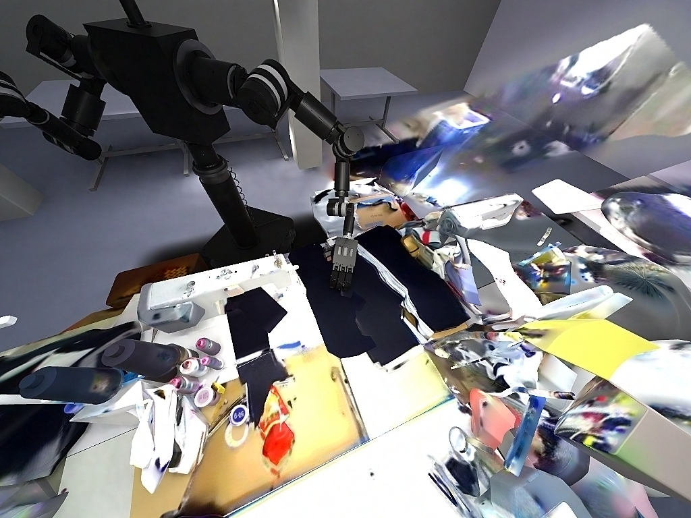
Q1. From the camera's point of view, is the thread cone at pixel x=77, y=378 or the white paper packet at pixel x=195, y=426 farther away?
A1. the white paper packet

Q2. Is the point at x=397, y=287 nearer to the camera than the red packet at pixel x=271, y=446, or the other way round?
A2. the red packet at pixel x=271, y=446

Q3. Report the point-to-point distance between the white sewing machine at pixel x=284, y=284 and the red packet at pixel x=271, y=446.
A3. 59.4 centimeters

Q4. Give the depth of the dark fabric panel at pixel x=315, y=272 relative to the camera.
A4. 113.9 centimeters

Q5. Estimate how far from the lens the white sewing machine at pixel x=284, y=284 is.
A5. 99.5 centimeters

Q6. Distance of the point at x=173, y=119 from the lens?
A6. 87.5 centimeters

